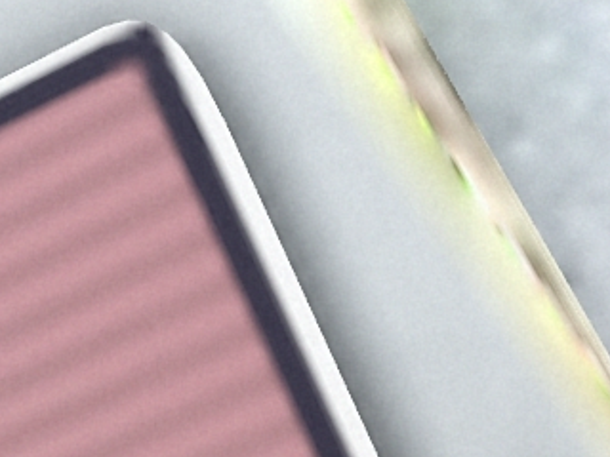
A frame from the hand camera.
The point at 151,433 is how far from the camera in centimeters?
about 15.3 centimeters
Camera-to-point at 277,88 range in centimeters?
about 16.2 centimeters
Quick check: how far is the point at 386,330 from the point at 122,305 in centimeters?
about 3.4 centimeters
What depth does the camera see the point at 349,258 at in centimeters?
about 16.0 centimeters
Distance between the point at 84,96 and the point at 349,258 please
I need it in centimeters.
about 4.0 centimeters
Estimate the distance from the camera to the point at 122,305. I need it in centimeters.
about 15.4 centimeters
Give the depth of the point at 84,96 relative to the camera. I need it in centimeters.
about 15.5 centimeters
